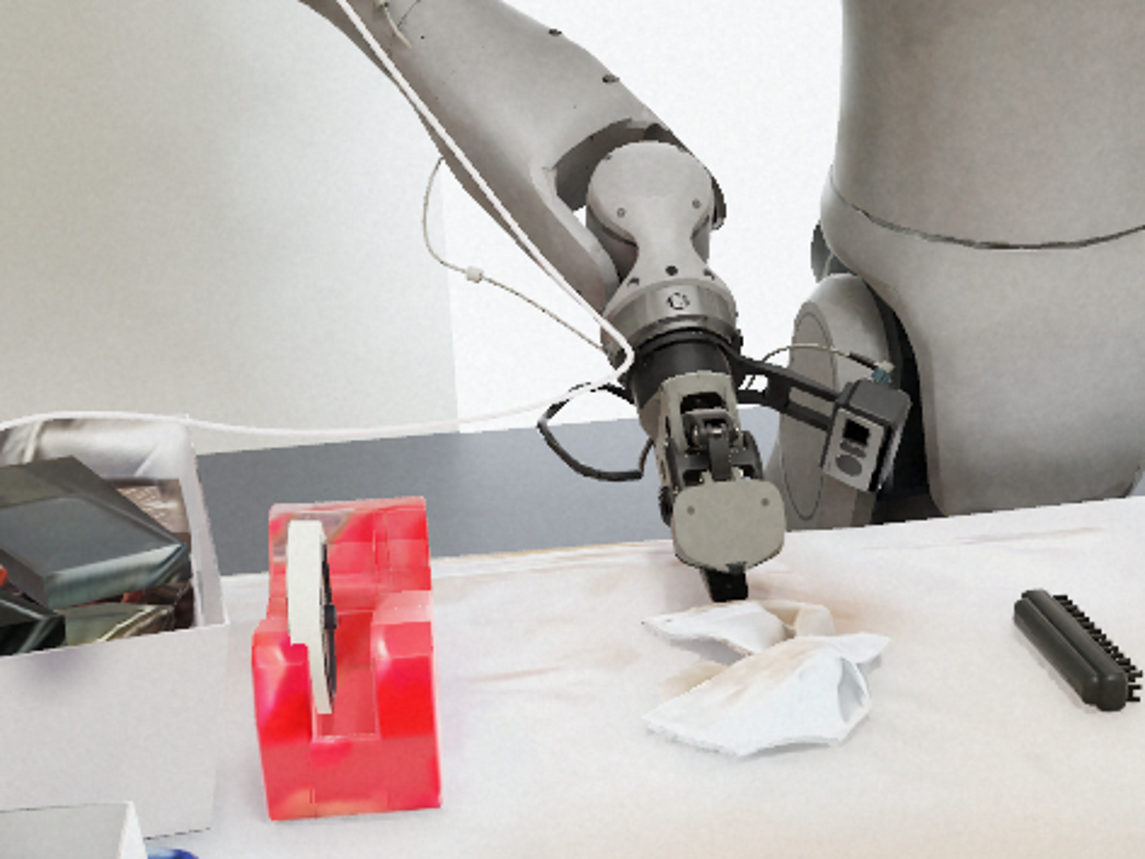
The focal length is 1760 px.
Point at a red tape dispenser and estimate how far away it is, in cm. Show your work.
Position in the image: (366, 727)
Opposite edges: (251, 664), (437, 651)
Span in pixels = √((437 - 251)² + (664 - 651)²) = 186 px
Actual span ≈ 7.9 cm
Depth = focal length × actual span / span in pixels = 1760 × 7.9 / 186 = 74.8 cm
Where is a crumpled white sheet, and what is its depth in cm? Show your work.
Position in the image: (754, 707)
Opposite edges: (668, 678), (866, 678)
Span in pixels = 866 - 668 = 198 px
Actual span ≈ 9.7 cm
Depth = focal length × actual span / span in pixels = 1760 × 9.7 / 198 = 86.2 cm
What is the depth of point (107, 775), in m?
0.744
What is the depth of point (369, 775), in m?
0.763
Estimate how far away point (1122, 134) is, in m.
1.013
